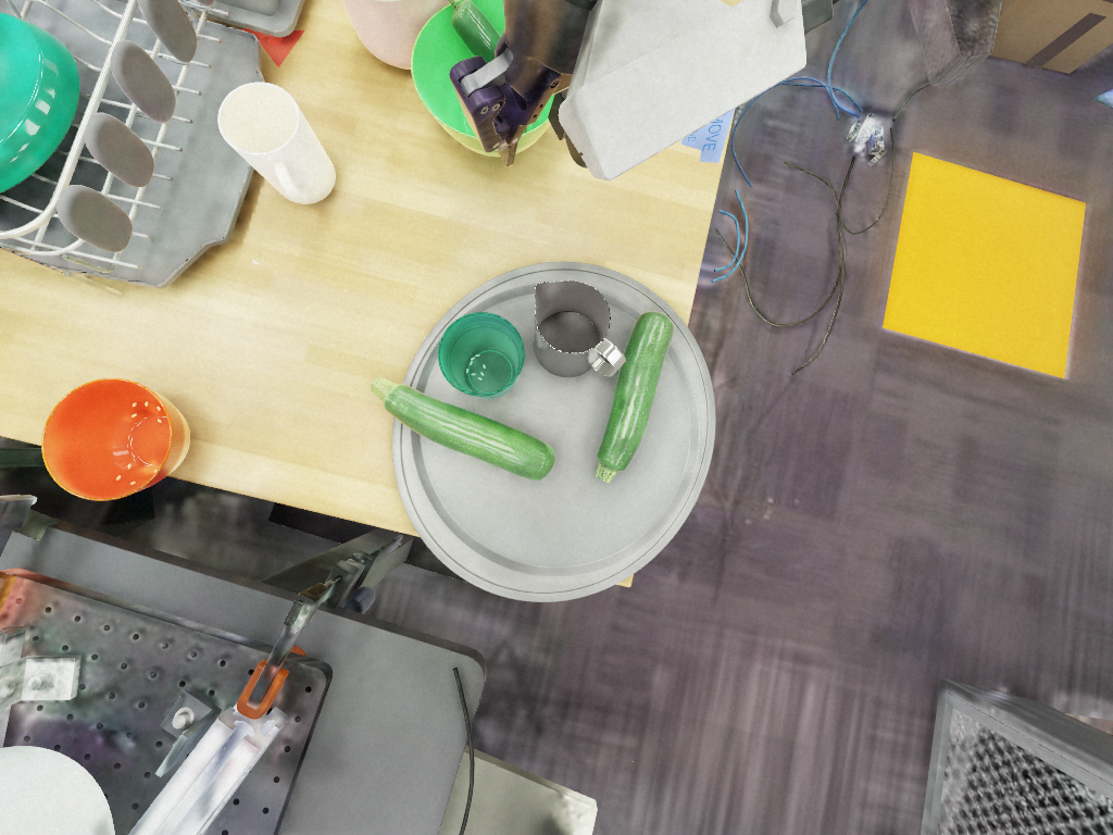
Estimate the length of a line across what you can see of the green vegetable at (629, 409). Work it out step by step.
Physical size: about 18.0 cm
Endpoints: (609, 482), (657, 311)
Size in the image = sqrt((657 - 609)^2 + (482 - 311)^2) = 178 px
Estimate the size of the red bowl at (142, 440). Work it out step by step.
Physical size: about 10.6 cm
Endpoints: (85, 383), (139, 491)
Size in the image = sqrt((139 - 85)^2 + (491 - 383)^2) = 121 px
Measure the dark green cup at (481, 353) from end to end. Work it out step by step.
Physical size: about 7.6 cm
Endpoints: (440, 340), (521, 367)
Size in the image = sqrt((521 - 440)^2 + (367 - 340)^2) = 85 px
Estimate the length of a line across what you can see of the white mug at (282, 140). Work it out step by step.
Physical size: about 6.7 cm
Endpoints: (255, 168), (305, 118)
Size in the image = sqrt((305 - 255)^2 + (168 - 118)^2) = 71 px
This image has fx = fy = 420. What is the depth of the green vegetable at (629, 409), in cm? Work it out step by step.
Depth = focal length * physical size / size in the image = 420 * 18.0 / 178 = 42.5 cm
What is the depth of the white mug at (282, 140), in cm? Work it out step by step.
Depth = focal length * physical size / size in the image = 420 * 6.7 / 71 = 39.6 cm
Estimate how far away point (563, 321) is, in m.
0.458
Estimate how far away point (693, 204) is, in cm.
48.4
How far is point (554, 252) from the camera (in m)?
0.469
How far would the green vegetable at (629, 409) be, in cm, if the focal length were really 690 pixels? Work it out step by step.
Depth = focal length * physical size / size in the image = 690 * 18.0 / 178 = 69.8 cm
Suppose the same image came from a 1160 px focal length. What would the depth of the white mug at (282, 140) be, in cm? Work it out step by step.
Depth = focal length * physical size / size in the image = 1160 * 6.7 / 71 = 109.5 cm
